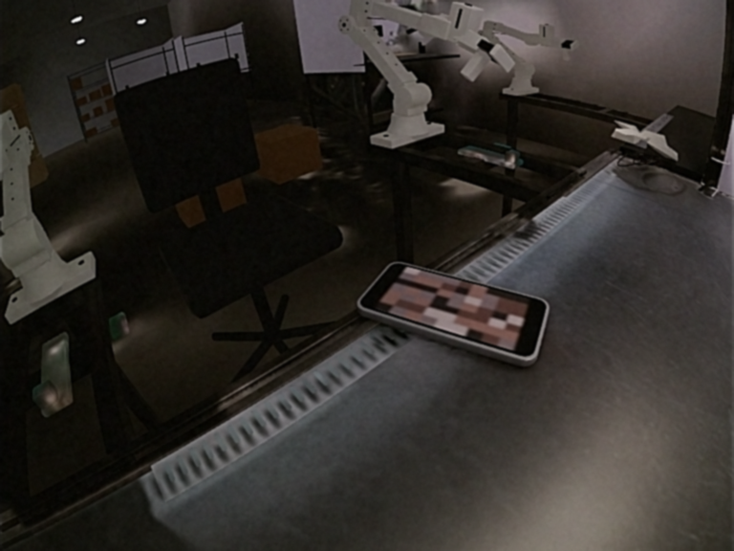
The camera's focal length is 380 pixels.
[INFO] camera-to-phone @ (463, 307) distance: 30.4cm
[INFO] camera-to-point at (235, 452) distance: 22.3cm
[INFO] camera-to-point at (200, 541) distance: 17.1cm
